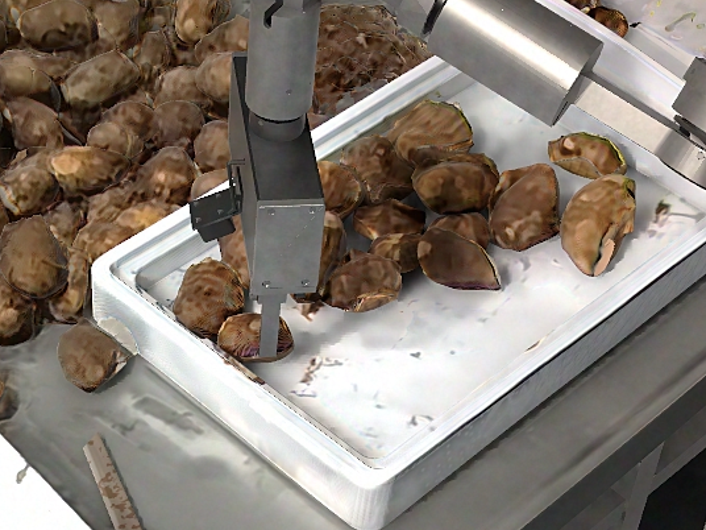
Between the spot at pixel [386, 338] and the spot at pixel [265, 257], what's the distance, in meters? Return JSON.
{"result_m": 0.221}
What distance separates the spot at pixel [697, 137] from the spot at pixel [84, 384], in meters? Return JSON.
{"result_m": 0.487}
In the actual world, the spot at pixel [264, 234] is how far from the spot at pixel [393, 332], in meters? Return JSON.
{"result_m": 0.243}
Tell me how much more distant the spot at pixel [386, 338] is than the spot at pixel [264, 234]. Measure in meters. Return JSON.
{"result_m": 0.211}
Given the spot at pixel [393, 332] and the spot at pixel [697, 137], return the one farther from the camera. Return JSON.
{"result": "spot at pixel [393, 332]"}
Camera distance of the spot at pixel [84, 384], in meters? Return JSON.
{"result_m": 1.337}
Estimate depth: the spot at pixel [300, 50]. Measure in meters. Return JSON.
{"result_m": 1.164}
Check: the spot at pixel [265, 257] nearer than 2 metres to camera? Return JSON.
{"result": true}
